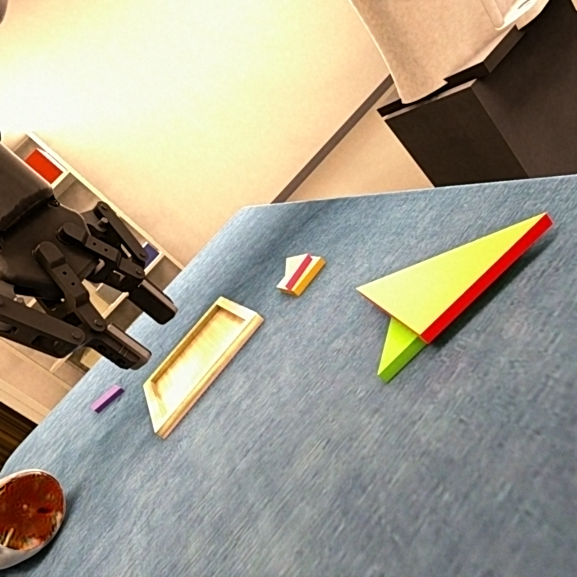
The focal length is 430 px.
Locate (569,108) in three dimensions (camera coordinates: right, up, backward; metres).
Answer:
(0.275, 0.176, -0.422)

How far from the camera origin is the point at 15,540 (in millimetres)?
311

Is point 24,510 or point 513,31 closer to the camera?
point 24,510

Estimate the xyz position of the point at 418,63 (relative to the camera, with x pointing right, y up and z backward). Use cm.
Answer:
(12.5, 21.7, -41.5)

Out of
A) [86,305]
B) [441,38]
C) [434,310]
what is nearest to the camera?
[434,310]

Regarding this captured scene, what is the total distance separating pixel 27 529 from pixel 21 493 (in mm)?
26

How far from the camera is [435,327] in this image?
0.573ft

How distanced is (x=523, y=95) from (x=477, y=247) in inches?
11.86

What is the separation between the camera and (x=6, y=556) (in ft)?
1.02

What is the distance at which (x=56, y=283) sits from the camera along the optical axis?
286 millimetres

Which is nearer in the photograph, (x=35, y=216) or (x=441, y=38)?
(x=35, y=216)

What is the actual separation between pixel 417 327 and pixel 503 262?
0.140 feet

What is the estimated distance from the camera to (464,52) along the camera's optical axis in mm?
391

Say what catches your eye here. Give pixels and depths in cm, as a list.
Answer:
- tangram tray (174, 376): 39.4 cm

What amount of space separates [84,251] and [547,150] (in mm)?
428

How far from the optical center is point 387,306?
8.05 inches

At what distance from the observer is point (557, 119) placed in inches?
16.48

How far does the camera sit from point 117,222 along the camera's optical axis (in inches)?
13.72
